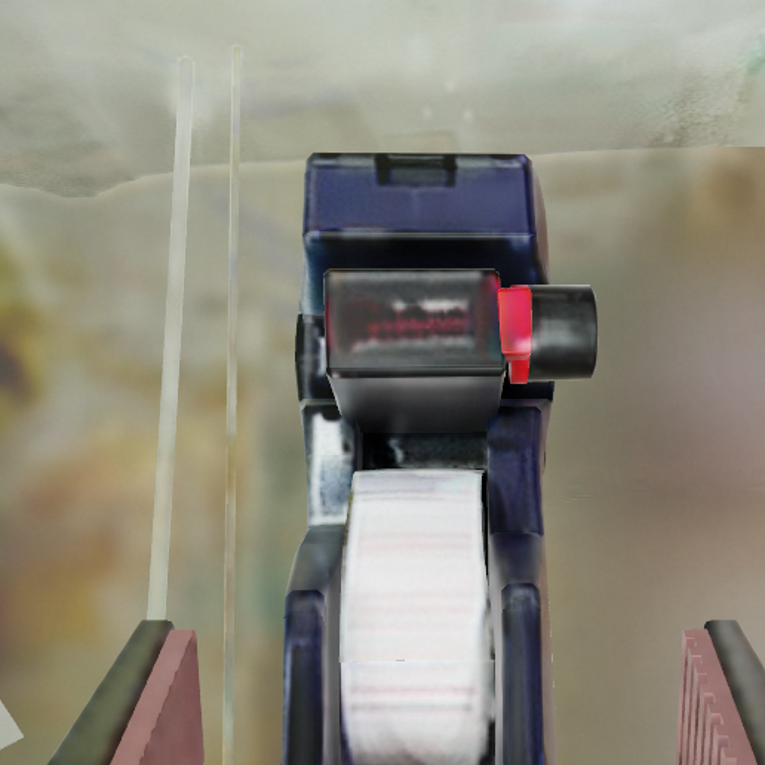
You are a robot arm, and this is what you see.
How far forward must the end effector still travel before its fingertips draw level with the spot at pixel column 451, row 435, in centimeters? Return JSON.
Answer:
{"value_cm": 8.8}
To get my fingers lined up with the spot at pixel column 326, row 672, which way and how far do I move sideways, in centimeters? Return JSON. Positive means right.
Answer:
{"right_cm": -1.6}
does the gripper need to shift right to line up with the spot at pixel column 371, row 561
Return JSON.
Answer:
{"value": false}
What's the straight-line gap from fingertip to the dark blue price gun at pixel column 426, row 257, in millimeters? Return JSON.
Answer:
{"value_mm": 90}
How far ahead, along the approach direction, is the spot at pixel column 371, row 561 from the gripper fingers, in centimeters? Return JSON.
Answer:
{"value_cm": 2.8}
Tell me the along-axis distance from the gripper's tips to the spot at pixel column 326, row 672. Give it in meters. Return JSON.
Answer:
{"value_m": 0.014}
